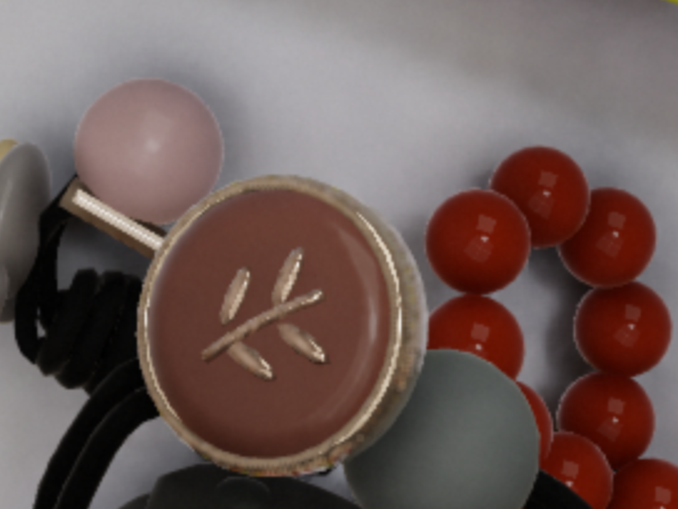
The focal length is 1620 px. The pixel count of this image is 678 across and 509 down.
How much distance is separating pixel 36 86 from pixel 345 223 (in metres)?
0.096

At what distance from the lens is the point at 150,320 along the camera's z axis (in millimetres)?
97

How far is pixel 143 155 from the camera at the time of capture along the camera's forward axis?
6.47 inches

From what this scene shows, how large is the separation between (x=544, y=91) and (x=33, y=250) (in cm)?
5.7

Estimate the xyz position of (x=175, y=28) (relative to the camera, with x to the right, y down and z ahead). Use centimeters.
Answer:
(-1.8, -2.4, 17.5)

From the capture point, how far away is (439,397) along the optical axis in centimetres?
9.8

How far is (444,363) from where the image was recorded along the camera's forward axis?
0.100 metres

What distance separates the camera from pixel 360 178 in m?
0.179

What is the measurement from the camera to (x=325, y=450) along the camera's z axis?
92 millimetres

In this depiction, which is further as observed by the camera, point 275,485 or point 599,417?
point 275,485

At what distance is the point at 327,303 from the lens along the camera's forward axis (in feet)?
0.303

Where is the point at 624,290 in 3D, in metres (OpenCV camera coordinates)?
(0.030, 0.004, 0.171)

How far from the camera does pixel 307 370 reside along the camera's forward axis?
0.092 metres

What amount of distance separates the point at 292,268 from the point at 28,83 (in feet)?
0.313

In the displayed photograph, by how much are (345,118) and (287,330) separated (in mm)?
86
